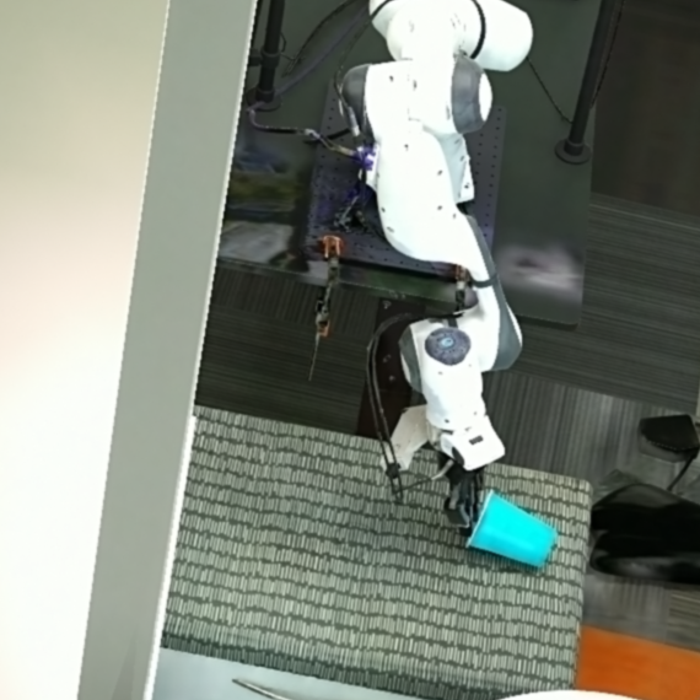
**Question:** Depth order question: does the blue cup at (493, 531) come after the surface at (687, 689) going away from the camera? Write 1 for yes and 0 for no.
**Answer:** 0

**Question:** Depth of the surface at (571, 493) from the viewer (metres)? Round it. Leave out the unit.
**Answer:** 4.6

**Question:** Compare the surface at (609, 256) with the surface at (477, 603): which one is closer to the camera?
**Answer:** surface at (477, 603)

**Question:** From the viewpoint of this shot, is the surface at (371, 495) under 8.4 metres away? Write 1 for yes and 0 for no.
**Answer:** 1

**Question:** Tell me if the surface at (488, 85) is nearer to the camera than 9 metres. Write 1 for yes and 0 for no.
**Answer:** 1

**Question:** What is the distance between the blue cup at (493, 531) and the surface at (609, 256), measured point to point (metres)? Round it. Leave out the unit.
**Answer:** 1.7

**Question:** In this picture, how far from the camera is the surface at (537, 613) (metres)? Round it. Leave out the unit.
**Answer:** 4.4

